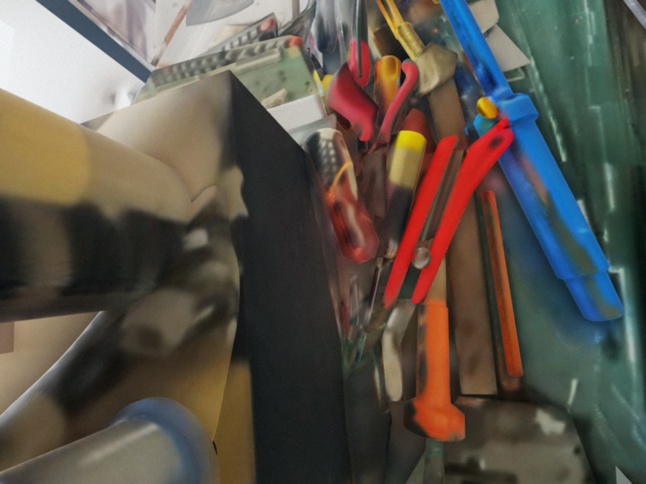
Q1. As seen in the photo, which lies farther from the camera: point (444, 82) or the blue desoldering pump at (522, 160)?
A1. point (444, 82)

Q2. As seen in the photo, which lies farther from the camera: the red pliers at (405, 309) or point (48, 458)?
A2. red pliers at (405, 309)

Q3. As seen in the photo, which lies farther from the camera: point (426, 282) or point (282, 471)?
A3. point (426, 282)

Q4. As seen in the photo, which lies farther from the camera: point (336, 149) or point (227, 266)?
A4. point (336, 149)

